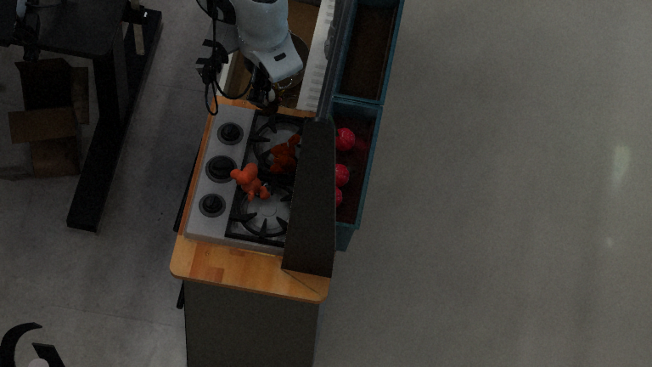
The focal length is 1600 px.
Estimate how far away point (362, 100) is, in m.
2.914
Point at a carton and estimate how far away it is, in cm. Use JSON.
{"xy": [41, 127], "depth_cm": 351.6}
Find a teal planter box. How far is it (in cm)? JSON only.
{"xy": [372, 114], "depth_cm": 292.2}
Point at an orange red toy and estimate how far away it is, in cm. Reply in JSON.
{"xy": [284, 165], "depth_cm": 294.5}
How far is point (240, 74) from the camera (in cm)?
323.8
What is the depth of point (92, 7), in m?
3.013
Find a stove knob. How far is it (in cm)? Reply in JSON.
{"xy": [223, 164], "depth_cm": 298.6}
